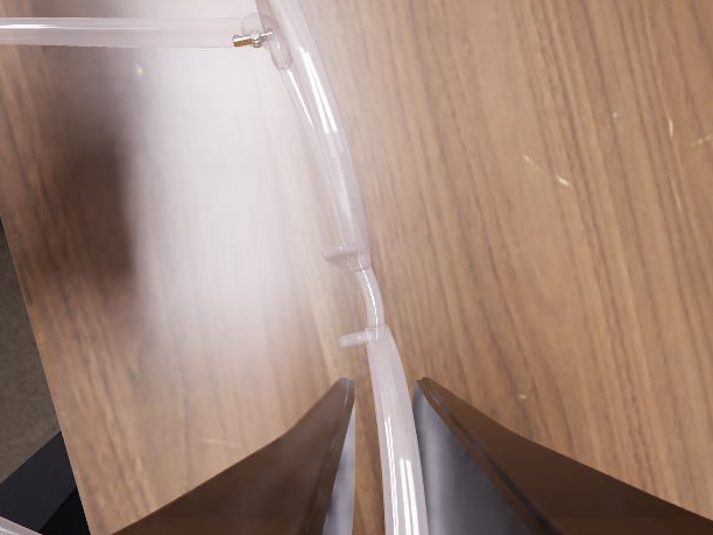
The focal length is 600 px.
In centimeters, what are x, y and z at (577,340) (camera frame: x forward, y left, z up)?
(26.1, -9.6, -3.2)

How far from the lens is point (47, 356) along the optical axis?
0.781 ft

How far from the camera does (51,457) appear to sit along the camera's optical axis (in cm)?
90.5

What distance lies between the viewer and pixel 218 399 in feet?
0.809

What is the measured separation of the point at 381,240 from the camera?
24.9 centimetres

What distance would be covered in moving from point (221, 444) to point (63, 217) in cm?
11.1

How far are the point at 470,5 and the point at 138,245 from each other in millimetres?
166

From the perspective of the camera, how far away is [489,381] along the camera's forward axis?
0.258 m

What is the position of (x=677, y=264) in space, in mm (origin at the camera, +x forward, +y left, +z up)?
(264, -141, 2)

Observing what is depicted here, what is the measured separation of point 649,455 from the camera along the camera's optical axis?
0.881 feet

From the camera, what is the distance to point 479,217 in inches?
9.96

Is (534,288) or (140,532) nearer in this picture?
(140,532)

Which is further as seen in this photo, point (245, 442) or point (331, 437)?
point (245, 442)

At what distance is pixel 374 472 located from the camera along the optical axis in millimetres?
256

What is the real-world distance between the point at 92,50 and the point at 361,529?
223 mm

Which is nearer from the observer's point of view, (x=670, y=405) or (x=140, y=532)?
(x=140, y=532)

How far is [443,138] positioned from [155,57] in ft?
0.390

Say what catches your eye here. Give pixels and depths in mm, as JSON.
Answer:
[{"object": "clear glasses", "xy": [406, 484], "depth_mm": 85}]
